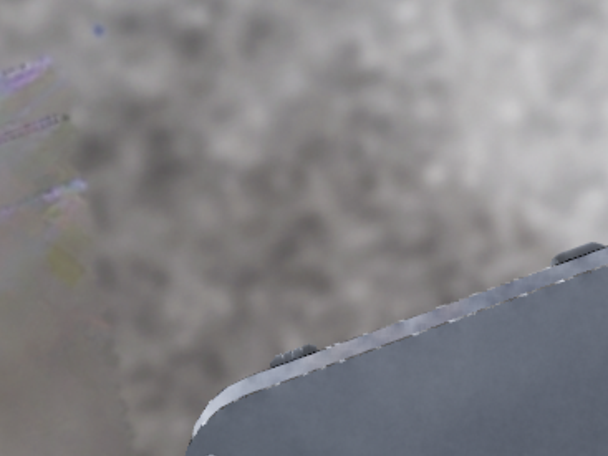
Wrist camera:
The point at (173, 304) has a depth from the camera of 1.24 m.
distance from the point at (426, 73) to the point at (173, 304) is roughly 0.34 m
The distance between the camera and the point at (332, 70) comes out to 1.24 m.
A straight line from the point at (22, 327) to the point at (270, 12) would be 0.39 m long.
